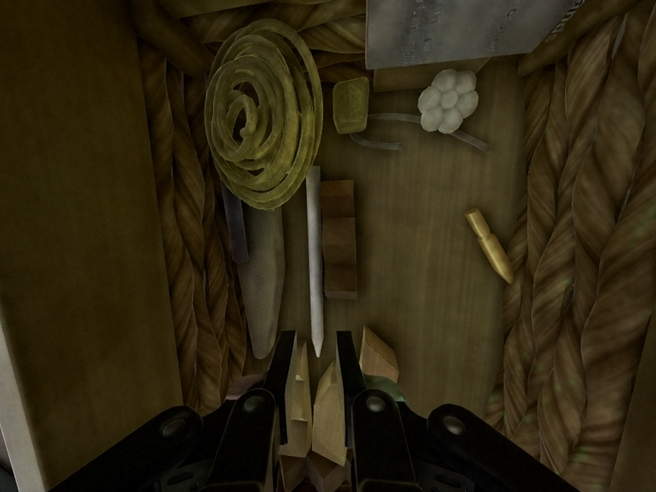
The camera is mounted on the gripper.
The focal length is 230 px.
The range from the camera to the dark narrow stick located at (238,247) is 134 mm.
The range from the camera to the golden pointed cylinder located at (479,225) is 133 mm.
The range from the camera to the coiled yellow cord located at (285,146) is 93 mm.
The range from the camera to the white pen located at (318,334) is 156 mm.
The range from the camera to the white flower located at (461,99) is 114 mm.
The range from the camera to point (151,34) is 83 mm.
